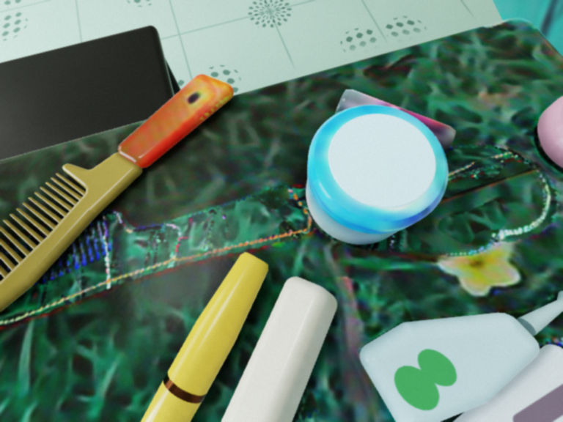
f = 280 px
Which one's further back, the spot at pixel (340, 50) or the elongated rounded block seen at (303, 338)?

The spot at pixel (340, 50)

Which one's further back, the spot at pixel (365, 179) or the spot at pixel (149, 42)?

The spot at pixel (149, 42)

Which one's further back, the yellow tube seen at (223, 305) or the spot at pixel (256, 154)?

The spot at pixel (256, 154)

Which one's further back, the spot at pixel (89, 179) or the spot at pixel (96, 371)?

The spot at pixel (89, 179)

how far away is the spot at pixel (176, 215) from the camera in this shot

5.8 in

In the actual world, the elongated rounded block seen at (303, 338) is how far from the yellow tube seen at (223, 305)?

1.4 in

how far between the spot at pixel (96, 371) and the spot at pixel (365, 179)

5.6 in

Measure the straight-line distance from the spot at pixel (256, 154) to the spot at pixel (89, 179).

3.5 in

